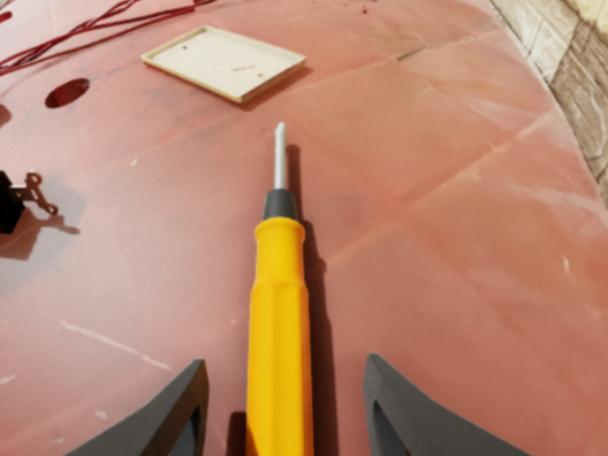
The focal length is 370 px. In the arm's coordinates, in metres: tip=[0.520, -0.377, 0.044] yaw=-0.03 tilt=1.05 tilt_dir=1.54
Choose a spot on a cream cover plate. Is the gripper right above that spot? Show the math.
Cream cover plate: pixel (206, 43)
Spot straight below the gripper: (285, 385)
Error right in the image ≈ -0.065 m
Error up in the image ≈ 0.260 m
Image right, in the arm's axes = (cos(yaw), sin(yaw)) = (cos(-0.03), sin(-0.03)) = (1.000, -0.030)
Image up, in the arm's axes = (-sin(yaw), cos(yaw)) = (0.030, 1.000)
Move = error right × image right + error up × image up = -0.065 × (1.000, -0.030) + 0.260 × (0.030, 1.000) = (-0.057, 0.262) m
New position = tip + move = (0.520, -0.377) + (-0.057, 0.262) = (0.463, -0.115) m
Distance to move = √((-0.057)² + 0.262²) = 0.268 m
Lined up (within 0.02 m)? 0.268 ≥ 0.02, so no
